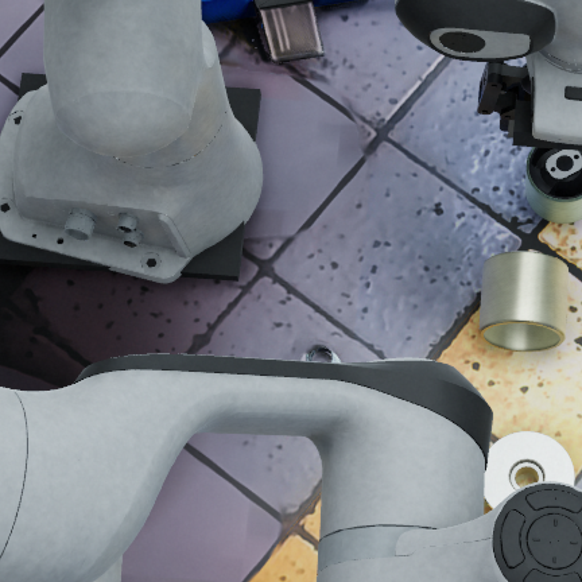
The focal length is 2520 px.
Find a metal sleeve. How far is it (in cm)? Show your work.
Position in the image: (515, 324)
Opposite edges: (481, 298), (567, 303)
Size in pixels = sqrt((567 - 481)**2 + (303 - 298)**2) = 86 px
Actual size ~ 6.9 cm
Depth = focal length * actual size / size in pixels = 2520 * 6.9 / 86 = 202.2 cm
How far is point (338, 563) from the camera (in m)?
1.427
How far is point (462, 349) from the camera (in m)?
2.040
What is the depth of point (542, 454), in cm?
198.4
